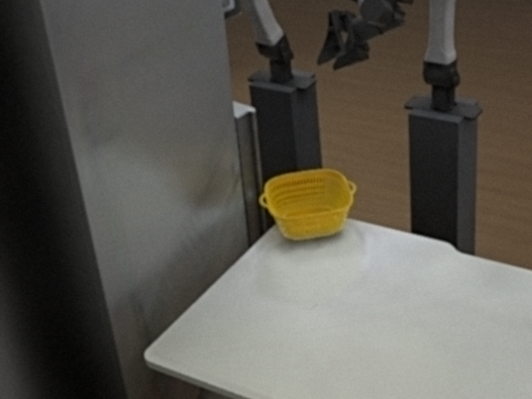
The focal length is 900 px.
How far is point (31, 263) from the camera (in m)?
1.854
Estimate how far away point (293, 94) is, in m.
2.522
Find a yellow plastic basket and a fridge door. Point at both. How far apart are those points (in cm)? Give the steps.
Yellow plastic basket: pixel (292, 219), depth ≈ 200.9 cm
Fridge door: pixel (246, 115), depth ≈ 204.8 cm
Difference in the image plane ≈ 26.0 cm
Depth difference = 204.8 − 200.9 = 3.9 cm
Total distance = √(difference in the image plane² + depth difference²) = √(26.0² + 3.9²) = 26.3 cm
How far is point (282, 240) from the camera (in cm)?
208.1
